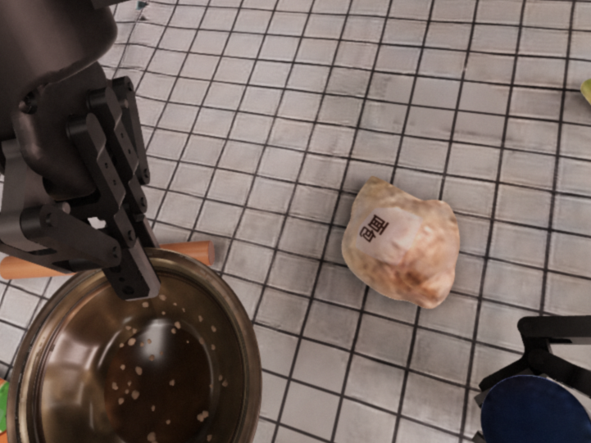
| real distance the bread at (421, 267) to point (38, 409) | 0.308 metres |
| point (534, 322) depth value | 0.307 metres |
| camera depth of point (456, 228) | 0.454 metres |
